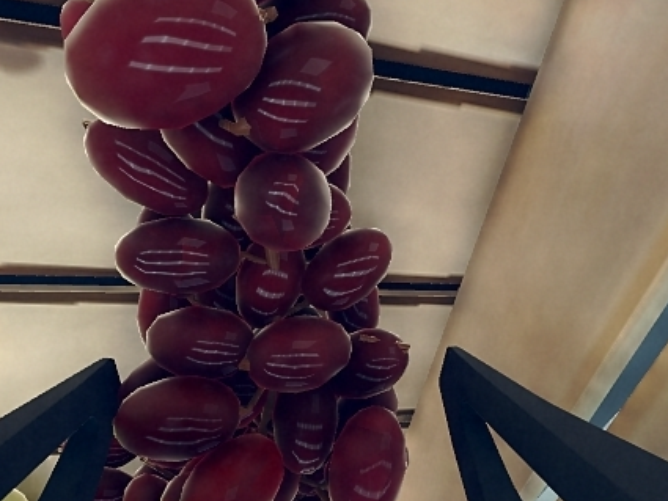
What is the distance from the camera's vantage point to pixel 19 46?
95 mm

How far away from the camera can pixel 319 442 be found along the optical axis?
99 millimetres

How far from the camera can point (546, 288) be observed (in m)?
0.121

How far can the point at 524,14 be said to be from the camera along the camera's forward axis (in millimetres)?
120

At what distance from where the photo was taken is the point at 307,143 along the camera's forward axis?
63 mm

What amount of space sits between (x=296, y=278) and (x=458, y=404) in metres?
0.052

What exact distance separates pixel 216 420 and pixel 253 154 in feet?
0.176

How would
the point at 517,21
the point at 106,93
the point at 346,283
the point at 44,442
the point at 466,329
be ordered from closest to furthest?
the point at 106,93
the point at 44,442
the point at 346,283
the point at 517,21
the point at 466,329

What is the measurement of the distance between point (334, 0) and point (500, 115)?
3.12 inches

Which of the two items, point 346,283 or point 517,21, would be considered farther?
point 517,21

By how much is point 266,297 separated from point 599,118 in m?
0.095

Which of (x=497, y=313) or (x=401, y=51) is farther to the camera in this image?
(x=497, y=313)

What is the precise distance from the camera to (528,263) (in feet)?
0.418

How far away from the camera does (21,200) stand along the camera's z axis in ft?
0.359

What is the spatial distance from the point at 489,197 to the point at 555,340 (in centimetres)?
5.3

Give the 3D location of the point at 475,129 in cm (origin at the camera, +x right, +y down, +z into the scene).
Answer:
(4.4, -3.7, 13.2)

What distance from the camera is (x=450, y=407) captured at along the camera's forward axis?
0.355ft

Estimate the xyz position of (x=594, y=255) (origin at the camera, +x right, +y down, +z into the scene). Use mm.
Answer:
(65, 2, 106)

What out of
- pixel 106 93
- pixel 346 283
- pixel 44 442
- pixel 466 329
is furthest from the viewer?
pixel 466 329

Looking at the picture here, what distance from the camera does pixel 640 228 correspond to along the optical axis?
96mm

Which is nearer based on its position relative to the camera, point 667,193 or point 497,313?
point 667,193

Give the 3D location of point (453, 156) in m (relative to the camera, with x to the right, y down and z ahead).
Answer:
(0.038, -0.030, 0.135)

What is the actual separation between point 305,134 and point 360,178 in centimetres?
7.0
